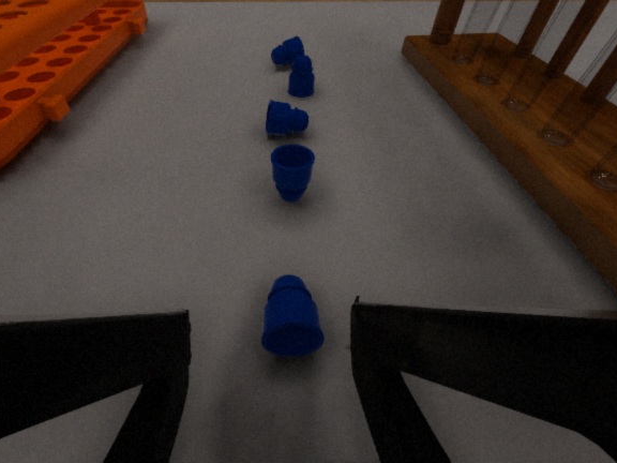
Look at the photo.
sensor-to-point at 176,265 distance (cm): 11
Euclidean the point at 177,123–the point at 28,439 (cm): 15
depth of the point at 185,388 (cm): 7
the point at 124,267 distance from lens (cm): 11
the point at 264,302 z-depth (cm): 10
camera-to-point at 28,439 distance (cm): 7
